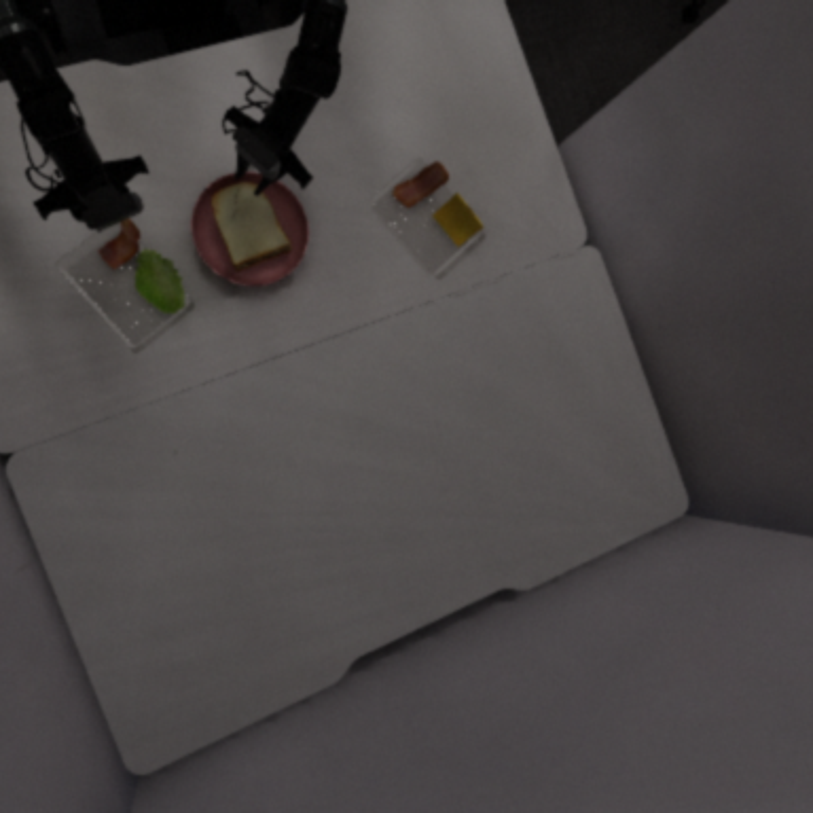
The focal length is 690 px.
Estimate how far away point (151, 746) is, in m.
1.193
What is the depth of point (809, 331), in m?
1.027
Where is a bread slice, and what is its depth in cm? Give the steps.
Position in the image: (236, 225)
Edges: (234, 184), (263, 255)
Size in pixels = √((263 - 234)² + (255 - 184)²) = 77 px
Real size ≈ 13.6 cm
Depth = focal length × real size / size in pixels = 690 × 13.6 / 77 = 121.9 cm
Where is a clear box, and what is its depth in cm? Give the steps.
Position in the image: (147, 322)
Edges: (84, 239), (167, 331)
Size in pixels = √((167 - 84)² + (331 - 239)²) = 124 px
Real size ≈ 20.4 cm
Depth = focal length × real size / size in pixels = 690 × 20.4 / 124 = 113.5 cm
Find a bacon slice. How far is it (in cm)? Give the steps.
Position in the image: (424, 183)
Edges: (398, 199), (444, 169)
Size in pixels = √((444 - 398)² + (199 - 169)²) = 55 px
Real size ≈ 10.7 cm
Depth = focal length × real size / size in pixels = 690 × 10.7 / 55 = 134.2 cm
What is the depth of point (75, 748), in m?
1.009
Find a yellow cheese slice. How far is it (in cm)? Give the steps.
Position in the image: (466, 225)
Edges: (444, 204), (470, 236)
Size in pixels = √((470 - 444)² + (236 - 204)²) = 41 px
Real size ≈ 8.0 cm
Depth = focal length × real size / size in pixels = 690 × 8.0 / 41 = 134.6 cm
